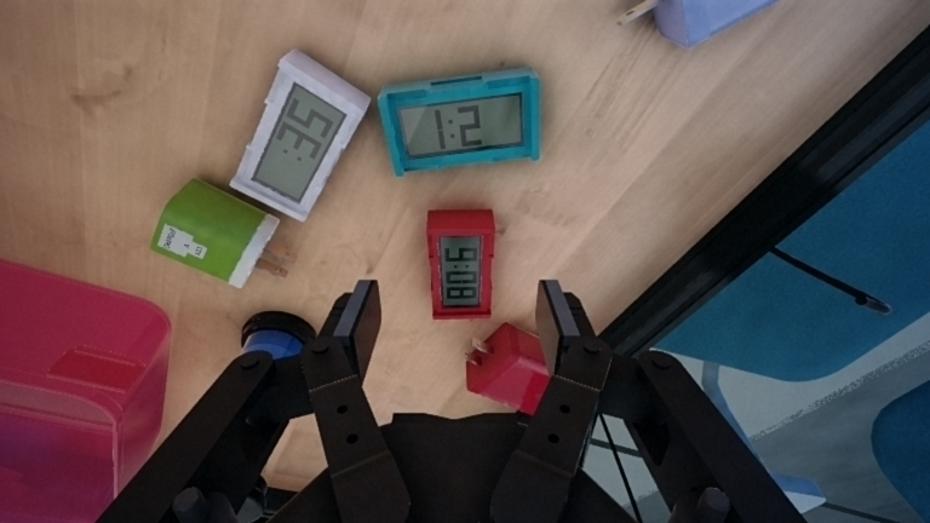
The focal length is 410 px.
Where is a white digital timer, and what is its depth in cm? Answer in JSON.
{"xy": [320, 99], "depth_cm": 15.9}
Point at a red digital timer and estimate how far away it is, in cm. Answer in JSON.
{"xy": [452, 279], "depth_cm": 21.8}
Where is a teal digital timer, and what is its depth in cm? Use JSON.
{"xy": [458, 107], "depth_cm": 16.2}
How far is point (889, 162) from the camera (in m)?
0.464
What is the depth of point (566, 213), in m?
0.212
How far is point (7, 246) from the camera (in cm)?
21.5
